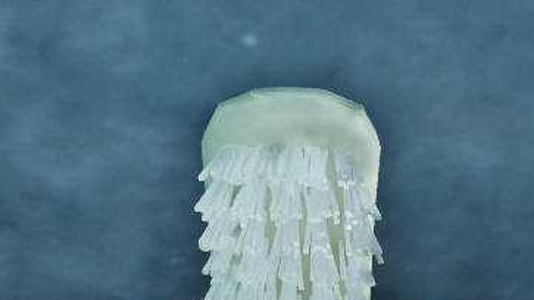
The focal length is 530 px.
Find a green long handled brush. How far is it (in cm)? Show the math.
Pixel: (286, 237)
Edge pixels: (210, 254), (380, 249)
Size in pixels = sqrt((380 - 210)**2 + (254 - 249)**2) = 170 px
Physical size ~ 3.3 cm
Distance = focal length * physical size / size in pixels = 530 * 3.3 / 170 = 10.3 cm
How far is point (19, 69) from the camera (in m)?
0.098
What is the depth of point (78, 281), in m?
0.123
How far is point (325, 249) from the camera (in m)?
0.094
